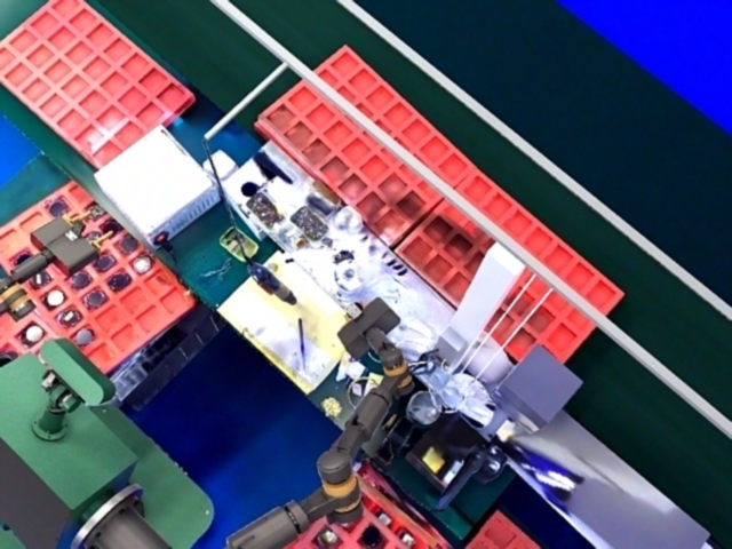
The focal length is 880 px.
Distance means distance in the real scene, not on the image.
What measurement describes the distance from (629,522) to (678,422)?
32.2 cm

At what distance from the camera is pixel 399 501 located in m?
2.214

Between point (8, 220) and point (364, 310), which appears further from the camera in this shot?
point (8, 220)

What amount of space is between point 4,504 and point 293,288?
0.879 metres

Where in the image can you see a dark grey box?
(535, 373)

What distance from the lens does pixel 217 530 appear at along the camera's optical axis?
9.106ft

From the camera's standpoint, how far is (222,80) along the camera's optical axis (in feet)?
8.171

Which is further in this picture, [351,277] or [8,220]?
[8,220]

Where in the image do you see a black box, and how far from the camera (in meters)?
[437, 459], 2.083 meters

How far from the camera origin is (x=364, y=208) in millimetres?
2329

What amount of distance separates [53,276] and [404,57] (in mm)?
1156

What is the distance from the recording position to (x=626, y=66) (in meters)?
2.551

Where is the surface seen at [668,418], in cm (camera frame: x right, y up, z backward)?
(77.0, -36.6, -224.9)

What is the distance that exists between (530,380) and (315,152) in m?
0.856

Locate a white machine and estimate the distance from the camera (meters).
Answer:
(151, 193), 2.235 meters

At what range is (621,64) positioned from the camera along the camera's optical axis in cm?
255.3

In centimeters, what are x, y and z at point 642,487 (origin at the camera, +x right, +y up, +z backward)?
(65.6, -50.7, -209.7)

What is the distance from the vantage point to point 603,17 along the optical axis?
3.392 meters

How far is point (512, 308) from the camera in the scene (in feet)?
7.425

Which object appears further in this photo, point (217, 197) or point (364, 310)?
point (217, 197)
